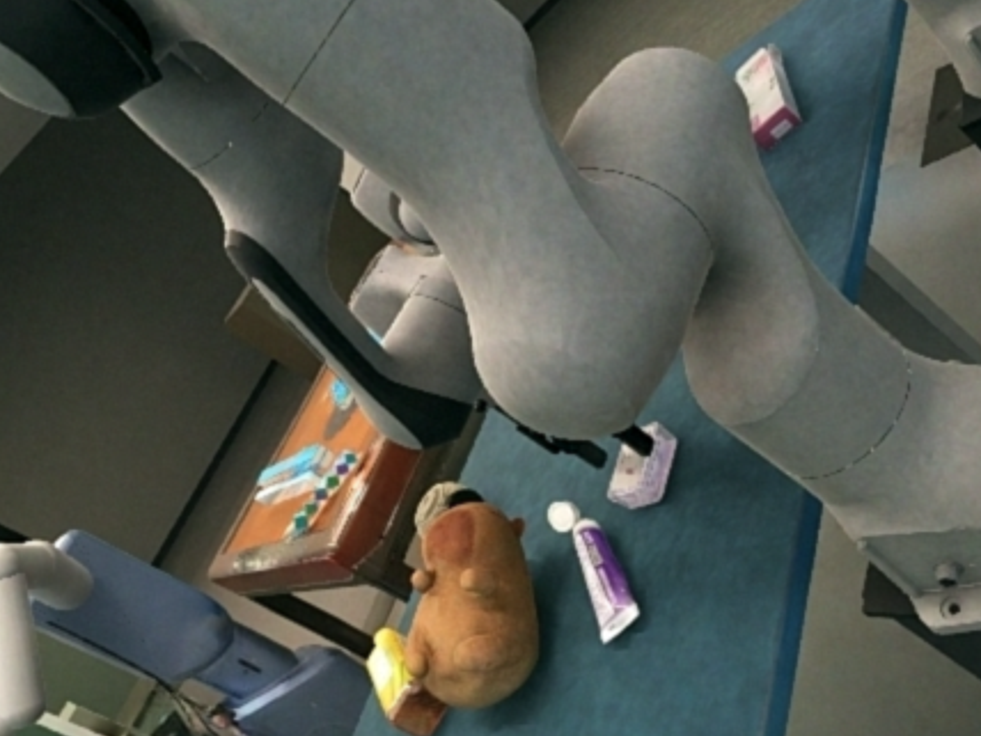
Prompt: The tan capybara plush width? (Unit: meters)
Response: roughly 0.128 m

Prompt: Distance of the toothpaste tube seen at 606,601 from the lens? (Unit: meters)
Response: roughly 0.850 m

Prompt: How long is the tan capybara plush from one end to the other? (Unit: meters)
Response: roughly 0.211 m

